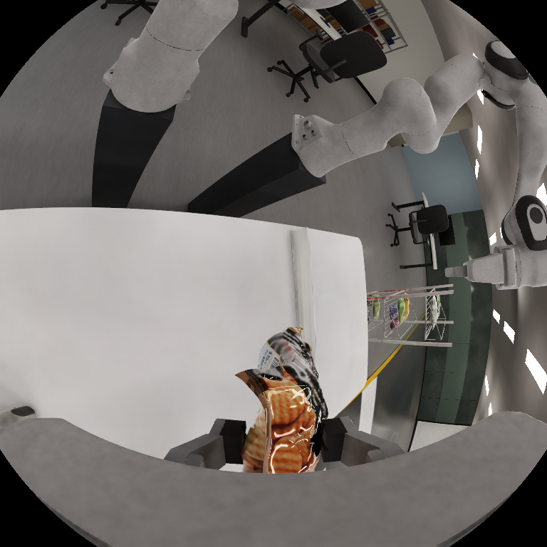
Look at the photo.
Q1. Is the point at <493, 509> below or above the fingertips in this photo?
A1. below

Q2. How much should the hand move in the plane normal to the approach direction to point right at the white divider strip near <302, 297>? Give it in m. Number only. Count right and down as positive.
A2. (0.061, -0.063)

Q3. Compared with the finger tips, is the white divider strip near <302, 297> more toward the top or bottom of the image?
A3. top

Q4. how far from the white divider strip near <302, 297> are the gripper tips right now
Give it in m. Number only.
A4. 0.414

